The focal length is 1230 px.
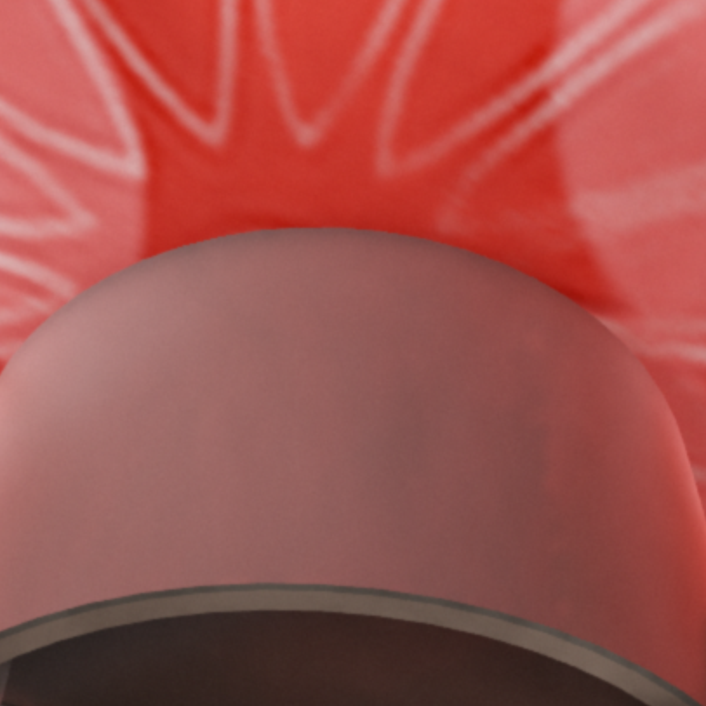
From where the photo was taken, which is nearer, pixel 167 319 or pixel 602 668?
pixel 602 668

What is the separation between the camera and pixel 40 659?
0.091m

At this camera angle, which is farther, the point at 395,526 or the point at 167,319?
the point at 167,319

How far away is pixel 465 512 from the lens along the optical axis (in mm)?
90

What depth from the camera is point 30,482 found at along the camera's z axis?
10.0 centimetres

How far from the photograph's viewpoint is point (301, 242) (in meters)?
0.116

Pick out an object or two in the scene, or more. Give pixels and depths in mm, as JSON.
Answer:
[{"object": "grey hollow cylinder", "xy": [393, 388], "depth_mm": 99}]

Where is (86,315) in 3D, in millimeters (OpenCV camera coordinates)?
(-26, -4, 118)

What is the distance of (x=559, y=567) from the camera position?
8.9 centimetres

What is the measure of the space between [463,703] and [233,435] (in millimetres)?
34

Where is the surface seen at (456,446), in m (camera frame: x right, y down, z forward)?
(0.008, 0.007, 0.096)

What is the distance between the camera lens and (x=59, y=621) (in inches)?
3.35

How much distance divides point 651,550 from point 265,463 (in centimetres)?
3.2

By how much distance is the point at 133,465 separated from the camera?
0.095 meters

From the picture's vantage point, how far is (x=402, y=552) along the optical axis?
85 mm

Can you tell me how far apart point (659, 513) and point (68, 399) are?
0.052 metres

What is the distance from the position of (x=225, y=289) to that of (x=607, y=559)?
0.041m
